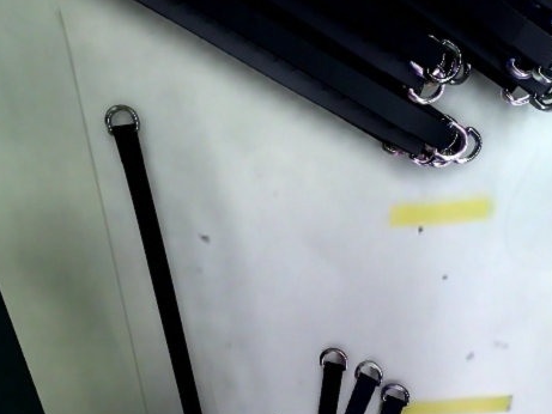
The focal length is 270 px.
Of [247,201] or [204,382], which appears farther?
[204,382]

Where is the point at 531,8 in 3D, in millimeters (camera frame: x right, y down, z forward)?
(147, -113, 143)

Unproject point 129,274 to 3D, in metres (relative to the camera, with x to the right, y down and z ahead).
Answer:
(-0.115, 0.057, 0.240)

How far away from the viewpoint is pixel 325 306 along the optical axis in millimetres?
224

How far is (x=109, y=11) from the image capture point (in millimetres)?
209

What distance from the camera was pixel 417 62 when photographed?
0.161m

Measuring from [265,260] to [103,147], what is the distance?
5.77 inches

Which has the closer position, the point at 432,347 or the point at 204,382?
the point at 432,347

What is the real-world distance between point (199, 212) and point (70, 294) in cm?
13.2

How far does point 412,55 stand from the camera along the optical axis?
160 mm

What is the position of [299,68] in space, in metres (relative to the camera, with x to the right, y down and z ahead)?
(0.018, -0.086, 0.176)

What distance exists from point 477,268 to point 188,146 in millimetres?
248

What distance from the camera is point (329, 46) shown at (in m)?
0.179

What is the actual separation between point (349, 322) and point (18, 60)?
12.29 inches

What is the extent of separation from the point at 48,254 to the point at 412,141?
29.3 cm

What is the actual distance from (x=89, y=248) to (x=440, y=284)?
287 mm

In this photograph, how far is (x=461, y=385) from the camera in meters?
0.219

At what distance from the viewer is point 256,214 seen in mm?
219

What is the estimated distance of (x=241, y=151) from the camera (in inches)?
8.36

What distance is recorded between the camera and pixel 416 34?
15.8cm

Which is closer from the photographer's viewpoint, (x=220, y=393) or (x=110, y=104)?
(x=110, y=104)
